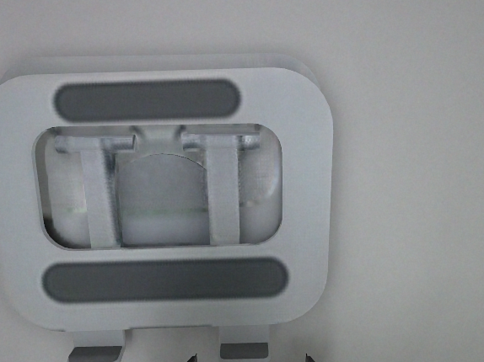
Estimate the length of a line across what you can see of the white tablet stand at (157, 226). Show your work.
Real size ≈ 12.5 cm
Endpoints: (154, 55), (159, 328)
Size in pixels = √((159 − 154)² + (328 − 55)²) = 273 px
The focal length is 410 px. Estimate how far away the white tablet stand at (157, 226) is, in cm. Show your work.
Distance from the camera = focal length × real size ÷ size in pixels = 410 × 12.5 ÷ 273 = 18.8 cm
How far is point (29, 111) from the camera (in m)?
0.173
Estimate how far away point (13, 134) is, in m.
0.175
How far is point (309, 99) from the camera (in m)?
0.174
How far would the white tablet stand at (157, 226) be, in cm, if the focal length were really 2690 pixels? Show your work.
Distance from the camera = focal length × real size ÷ size in pixels = 2690 × 12.5 ÷ 273 = 123.2 cm
